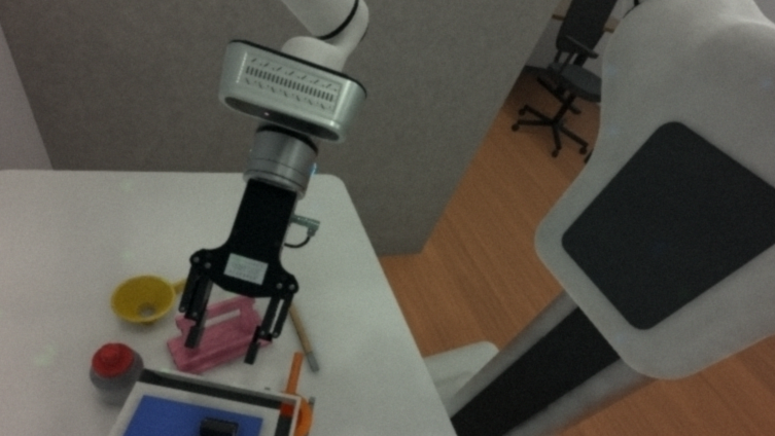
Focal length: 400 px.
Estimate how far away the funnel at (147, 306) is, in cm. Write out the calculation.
Physical size ≈ 6.6 cm
Endpoints: (146, 325), (150, 275)
Apparent size = √((150 - 146)² + (325 - 275)²) = 50 px
Depth = focal length · physical size / apparent size = 400 · 6.6 / 50 = 52.8 cm
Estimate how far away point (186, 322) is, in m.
0.491
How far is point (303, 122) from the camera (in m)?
0.274
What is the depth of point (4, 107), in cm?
74.6
